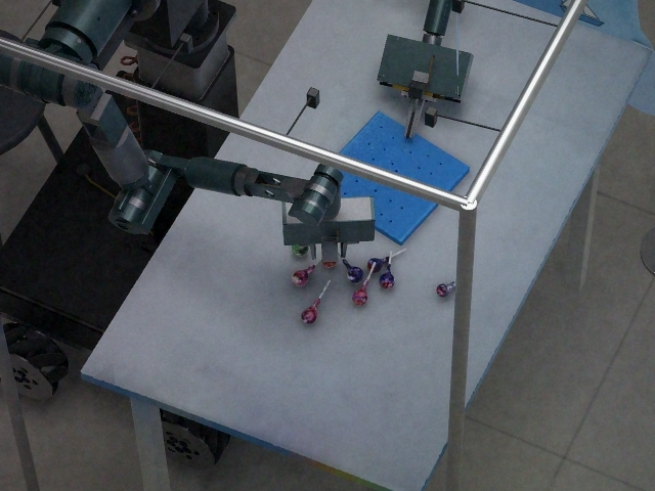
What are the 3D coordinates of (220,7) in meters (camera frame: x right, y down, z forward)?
(-0.185, -0.412, 4.599)

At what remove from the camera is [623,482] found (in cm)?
513.6

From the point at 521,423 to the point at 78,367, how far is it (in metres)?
0.886

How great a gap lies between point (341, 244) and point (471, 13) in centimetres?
60.4

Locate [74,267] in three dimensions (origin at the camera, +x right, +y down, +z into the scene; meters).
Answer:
(-0.485, 0.042, 5.089)

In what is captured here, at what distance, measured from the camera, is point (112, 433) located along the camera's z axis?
17.091ft

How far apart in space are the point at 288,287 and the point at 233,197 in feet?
0.682

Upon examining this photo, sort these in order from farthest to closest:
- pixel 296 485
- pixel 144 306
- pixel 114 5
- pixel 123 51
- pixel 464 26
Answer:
1. pixel 123 51
2. pixel 296 485
3. pixel 464 26
4. pixel 144 306
5. pixel 114 5

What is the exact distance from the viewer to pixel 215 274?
14.864 ft

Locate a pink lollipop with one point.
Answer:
(308, 317)

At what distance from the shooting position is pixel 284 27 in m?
5.742

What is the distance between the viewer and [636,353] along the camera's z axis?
5291 mm

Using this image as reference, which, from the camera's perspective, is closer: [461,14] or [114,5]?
[114,5]

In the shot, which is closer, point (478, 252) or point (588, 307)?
point (478, 252)

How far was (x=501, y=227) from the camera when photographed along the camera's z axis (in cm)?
457.4

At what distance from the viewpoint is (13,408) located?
442.7cm

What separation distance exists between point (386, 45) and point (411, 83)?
0.085 m

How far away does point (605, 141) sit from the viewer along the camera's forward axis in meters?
4.669
